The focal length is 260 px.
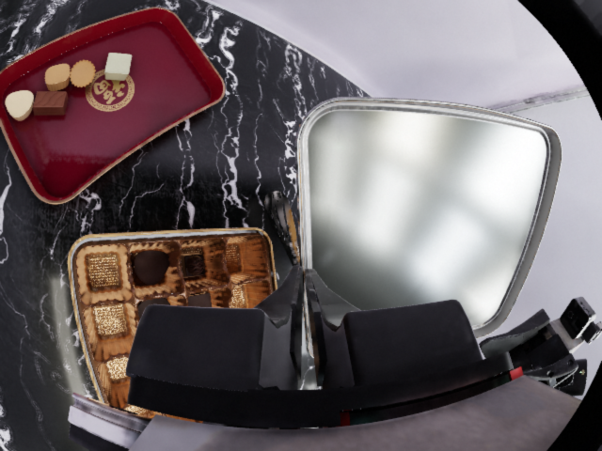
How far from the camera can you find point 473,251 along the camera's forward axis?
0.157 m

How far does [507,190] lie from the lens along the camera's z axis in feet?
0.447

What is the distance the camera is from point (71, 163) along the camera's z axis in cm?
16.6

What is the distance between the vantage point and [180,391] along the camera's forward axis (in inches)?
1.05

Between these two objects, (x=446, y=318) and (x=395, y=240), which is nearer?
(x=446, y=318)

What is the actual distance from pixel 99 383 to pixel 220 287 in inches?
5.25

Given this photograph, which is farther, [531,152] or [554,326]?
[554,326]

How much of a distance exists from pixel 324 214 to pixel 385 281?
65mm

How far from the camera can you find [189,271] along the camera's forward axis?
0.717 feet

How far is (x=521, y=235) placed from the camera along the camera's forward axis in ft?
0.498

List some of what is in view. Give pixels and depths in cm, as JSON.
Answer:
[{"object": "dark rounded chocolate", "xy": [151, 261], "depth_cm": 19.6}, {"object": "brown rectangular chocolate", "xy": [55, 102], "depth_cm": 14.2}, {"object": "white square chocolate", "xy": [118, 62], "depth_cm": 18.4}]

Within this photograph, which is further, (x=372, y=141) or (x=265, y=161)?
(x=265, y=161)

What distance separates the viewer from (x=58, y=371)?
0.132 metres

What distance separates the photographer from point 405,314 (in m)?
0.036

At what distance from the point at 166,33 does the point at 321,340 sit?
36.8 centimetres

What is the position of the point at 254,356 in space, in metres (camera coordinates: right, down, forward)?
(-0.006, 0.017, 0.031)

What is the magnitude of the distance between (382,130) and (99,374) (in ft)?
0.803

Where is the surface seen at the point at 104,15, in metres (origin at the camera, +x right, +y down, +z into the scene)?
(-0.240, -0.257, 0.176)
